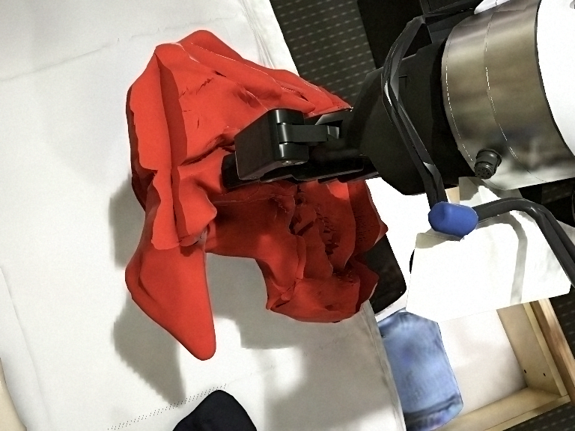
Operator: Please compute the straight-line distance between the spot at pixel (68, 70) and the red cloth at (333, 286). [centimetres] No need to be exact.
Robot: 35
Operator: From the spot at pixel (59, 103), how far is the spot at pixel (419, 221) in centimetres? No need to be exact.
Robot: 80
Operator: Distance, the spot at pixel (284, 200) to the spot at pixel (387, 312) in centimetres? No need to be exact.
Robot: 85
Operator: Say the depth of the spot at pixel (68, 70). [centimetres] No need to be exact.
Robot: 67
